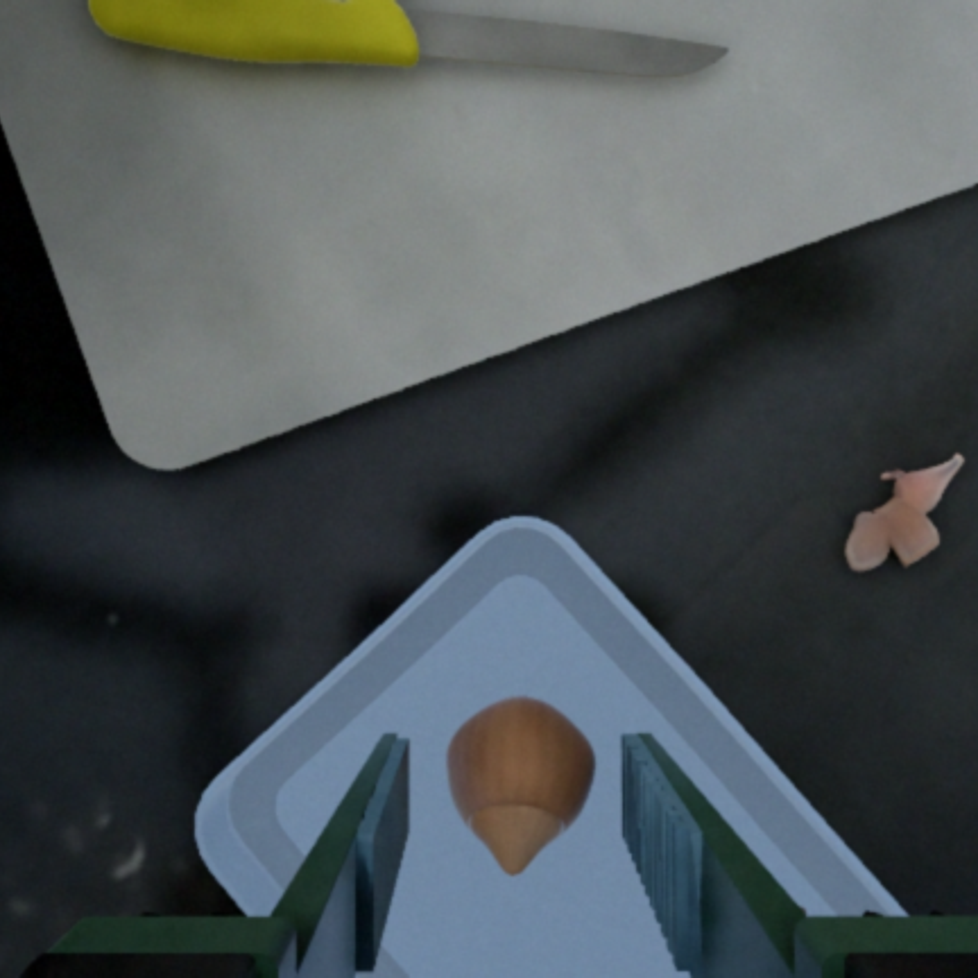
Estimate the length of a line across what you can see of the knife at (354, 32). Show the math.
Real size ≈ 17.6 cm
Opposite edges: (97, 23), (719, 46)
Apparent size = √((719 − 97)² + (46 − 23)²) = 622 px
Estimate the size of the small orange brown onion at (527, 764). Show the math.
Real size ≈ 3.4 cm
Opposite edges: (464, 823), (573, 724)
Apparent size = √((573 − 464)² + (823 − 724)²) = 147 px
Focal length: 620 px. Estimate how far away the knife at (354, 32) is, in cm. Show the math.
Depth = focal length × real size / apparent size = 620 × 17.6 / 622 = 17.5 cm
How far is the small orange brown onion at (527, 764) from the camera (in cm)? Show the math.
Depth = focal length × real size / apparent size = 620 × 3.4 / 147 = 14.3 cm
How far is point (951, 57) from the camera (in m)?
0.18
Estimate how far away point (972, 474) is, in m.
0.18
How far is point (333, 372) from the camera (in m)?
0.18
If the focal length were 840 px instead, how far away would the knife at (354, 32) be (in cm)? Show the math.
Depth = focal length × real size / apparent size = 840 × 17.6 / 622 = 23.8 cm
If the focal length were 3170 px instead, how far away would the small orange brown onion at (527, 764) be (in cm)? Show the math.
Depth = focal length × real size / apparent size = 3170 × 3.4 / 147 = 73.3 cm
